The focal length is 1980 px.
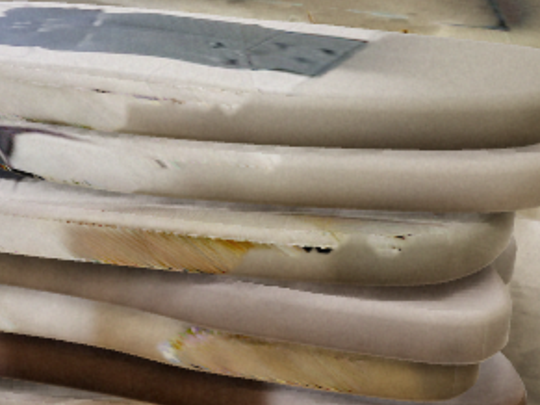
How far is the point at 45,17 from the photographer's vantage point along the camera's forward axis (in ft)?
2.656

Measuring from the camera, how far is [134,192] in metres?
0.763

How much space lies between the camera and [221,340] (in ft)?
2.519

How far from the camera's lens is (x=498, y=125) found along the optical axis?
2.512ft

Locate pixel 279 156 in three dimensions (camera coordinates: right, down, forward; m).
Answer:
(0.004, -0.017, 0.754)

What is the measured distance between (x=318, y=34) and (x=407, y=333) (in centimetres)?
14.1

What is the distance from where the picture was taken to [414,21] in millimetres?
1273

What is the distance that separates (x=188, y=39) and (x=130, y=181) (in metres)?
0.069

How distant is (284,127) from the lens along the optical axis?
755mm

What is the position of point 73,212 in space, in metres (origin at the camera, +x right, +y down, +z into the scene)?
(-0.074, 0.004, 0.754)

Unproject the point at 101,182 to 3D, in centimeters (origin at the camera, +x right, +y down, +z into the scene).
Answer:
(-6.5, -0.7, 76.2)

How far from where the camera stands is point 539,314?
36.66 inches

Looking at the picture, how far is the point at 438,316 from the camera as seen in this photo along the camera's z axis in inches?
29.30

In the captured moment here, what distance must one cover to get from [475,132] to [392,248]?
2.25 inches

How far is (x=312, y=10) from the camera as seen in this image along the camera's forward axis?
4.200ft

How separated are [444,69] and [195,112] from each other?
0.349 ft
